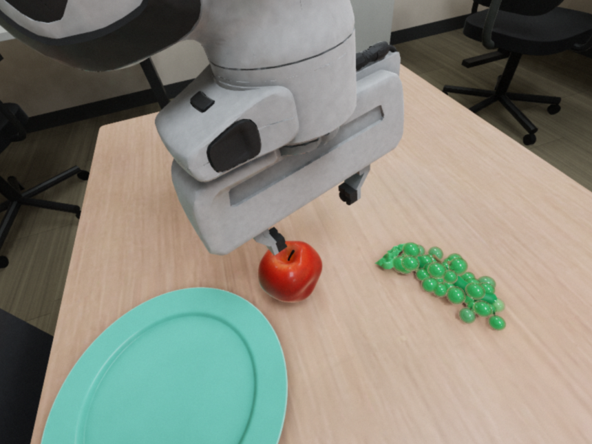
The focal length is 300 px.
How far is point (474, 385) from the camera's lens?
296 millimetres

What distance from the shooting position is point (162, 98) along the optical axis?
1.87 meters

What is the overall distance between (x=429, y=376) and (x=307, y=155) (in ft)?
0.84

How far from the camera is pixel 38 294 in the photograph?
1266mm

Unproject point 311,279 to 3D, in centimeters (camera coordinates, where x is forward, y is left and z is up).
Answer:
(33.5, -1.8, -6.3)

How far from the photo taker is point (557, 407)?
276mm

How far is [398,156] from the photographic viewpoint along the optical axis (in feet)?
1.77

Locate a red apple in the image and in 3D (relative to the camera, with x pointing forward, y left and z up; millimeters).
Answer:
(277, 274), at (325, 20, -56)

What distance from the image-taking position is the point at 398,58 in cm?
23.9

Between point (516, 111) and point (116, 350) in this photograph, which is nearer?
point (116, 350)

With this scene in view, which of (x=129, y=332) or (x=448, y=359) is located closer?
(x=448, y=359)

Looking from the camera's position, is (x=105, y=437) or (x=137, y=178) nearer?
(x=105, y=437)

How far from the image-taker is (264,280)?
0.34m

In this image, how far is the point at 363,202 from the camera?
475mm

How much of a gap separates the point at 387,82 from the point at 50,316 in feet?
4.83

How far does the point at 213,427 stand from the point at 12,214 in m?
1.72

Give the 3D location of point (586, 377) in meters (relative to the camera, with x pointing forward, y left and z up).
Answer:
(0.289, -0.282, -0.151)

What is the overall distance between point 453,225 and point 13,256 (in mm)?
1825
